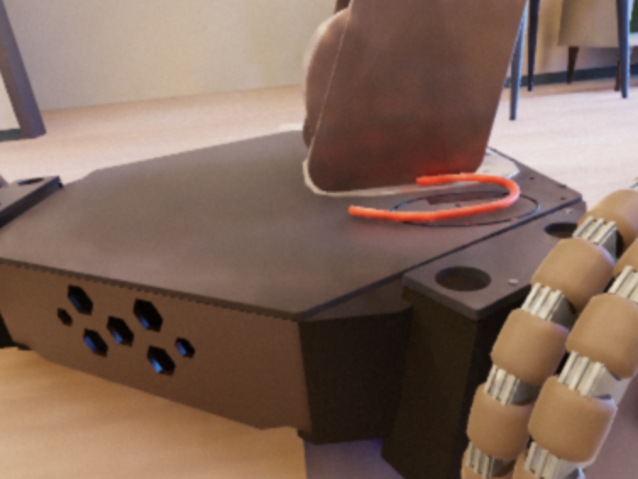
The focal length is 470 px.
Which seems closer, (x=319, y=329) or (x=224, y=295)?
(x=319, y=329)

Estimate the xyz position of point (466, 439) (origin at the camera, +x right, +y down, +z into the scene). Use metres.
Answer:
(0.072, 0.098, 0.225)

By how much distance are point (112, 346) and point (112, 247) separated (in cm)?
6.8

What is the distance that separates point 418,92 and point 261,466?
0.30 metres

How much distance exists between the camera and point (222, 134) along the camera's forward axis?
5.242 feet

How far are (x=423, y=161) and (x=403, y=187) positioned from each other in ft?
0.08

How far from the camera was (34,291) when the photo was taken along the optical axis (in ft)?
1.08

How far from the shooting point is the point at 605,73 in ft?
6.62

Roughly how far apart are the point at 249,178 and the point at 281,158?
81 mm

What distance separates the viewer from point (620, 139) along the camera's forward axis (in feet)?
3.49

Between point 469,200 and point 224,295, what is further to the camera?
point 469,200

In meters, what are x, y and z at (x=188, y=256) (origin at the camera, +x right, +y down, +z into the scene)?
(-0.084, 0.011, 0.302)

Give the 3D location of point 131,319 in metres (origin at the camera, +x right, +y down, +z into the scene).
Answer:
(-0.117, 0.050, 0.290)

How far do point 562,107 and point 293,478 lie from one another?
4.996 ft

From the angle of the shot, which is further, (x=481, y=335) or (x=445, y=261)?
(x=445, y=261)

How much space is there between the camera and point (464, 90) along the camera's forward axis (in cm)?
36.5

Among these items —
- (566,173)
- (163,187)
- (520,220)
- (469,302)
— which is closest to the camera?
(469,302)

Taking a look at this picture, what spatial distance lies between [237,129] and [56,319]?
1.41m

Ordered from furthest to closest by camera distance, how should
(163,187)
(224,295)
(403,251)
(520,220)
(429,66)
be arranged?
(163,187) > (429,66) > (520,220) > (403,251) > (224,295)

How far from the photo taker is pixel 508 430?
0.17m

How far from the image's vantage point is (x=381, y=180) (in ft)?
1.27

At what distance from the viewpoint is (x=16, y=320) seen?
0.36m

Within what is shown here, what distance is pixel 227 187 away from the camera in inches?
17.60
